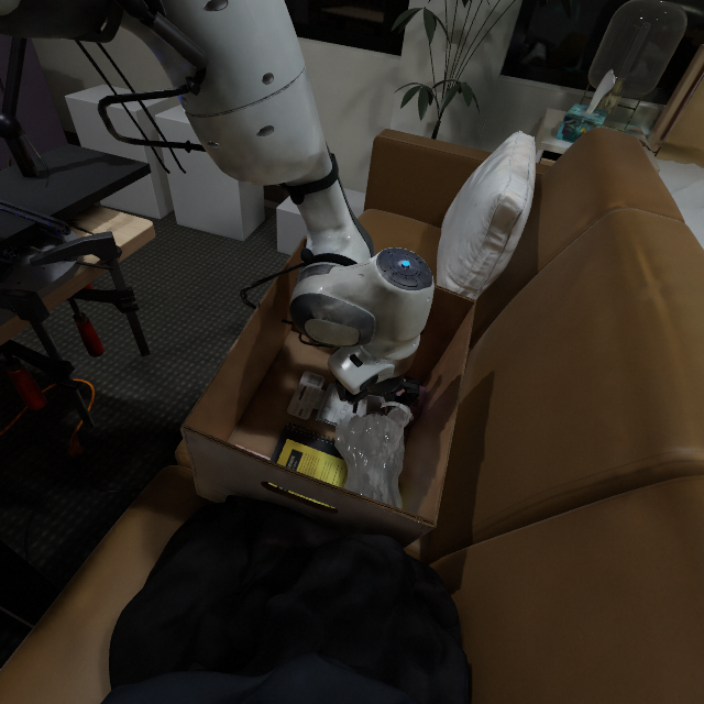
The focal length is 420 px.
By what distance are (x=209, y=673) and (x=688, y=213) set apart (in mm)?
1678

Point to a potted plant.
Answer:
[425, 91]

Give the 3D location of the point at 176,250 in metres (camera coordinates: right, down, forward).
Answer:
(-0.847, -0.491, 2.006)

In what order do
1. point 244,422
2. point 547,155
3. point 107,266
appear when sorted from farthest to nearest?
point 547,155 > point 244,422 > point 107,266

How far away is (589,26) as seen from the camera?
1649mm

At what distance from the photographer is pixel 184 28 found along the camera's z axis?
0.28 metres

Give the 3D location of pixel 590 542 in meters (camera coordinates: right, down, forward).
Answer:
(0.236, 0.189, 0.411)

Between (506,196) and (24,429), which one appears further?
(24,429)

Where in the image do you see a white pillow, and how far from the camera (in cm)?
(508, 187), 87.1 cm

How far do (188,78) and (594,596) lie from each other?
0.53 m

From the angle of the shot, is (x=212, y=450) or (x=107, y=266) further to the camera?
(x=107, y=266)

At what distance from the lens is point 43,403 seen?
2.120ft

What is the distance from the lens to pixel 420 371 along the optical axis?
34.67 inches

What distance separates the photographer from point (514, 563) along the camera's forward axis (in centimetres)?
47.8

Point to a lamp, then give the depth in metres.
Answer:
(651,40), 1.354 metres

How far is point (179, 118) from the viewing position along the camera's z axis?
5.963 feet

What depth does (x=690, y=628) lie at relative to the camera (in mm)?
303

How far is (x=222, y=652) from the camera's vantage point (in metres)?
0.44

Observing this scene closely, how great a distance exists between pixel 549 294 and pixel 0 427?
60.56 inches

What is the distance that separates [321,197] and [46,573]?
111.0 cm
